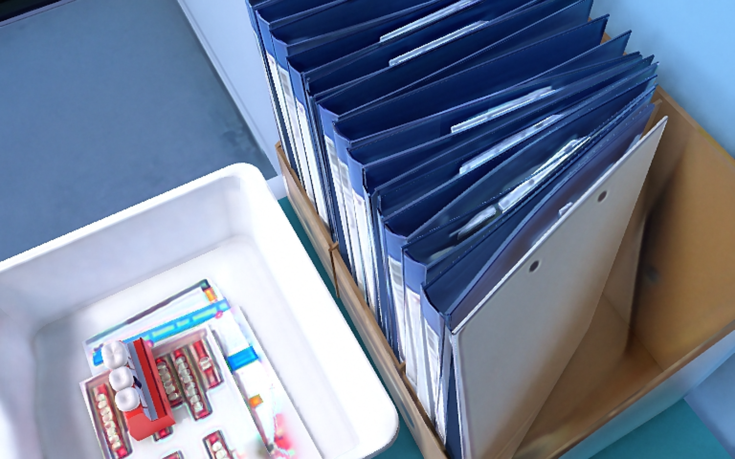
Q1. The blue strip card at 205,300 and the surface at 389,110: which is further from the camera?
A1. The blue strip card at 205,300

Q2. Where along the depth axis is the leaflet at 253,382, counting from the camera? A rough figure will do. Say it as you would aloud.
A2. Twenty-seven inches

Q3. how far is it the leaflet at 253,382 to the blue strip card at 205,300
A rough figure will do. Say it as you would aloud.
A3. Four inches

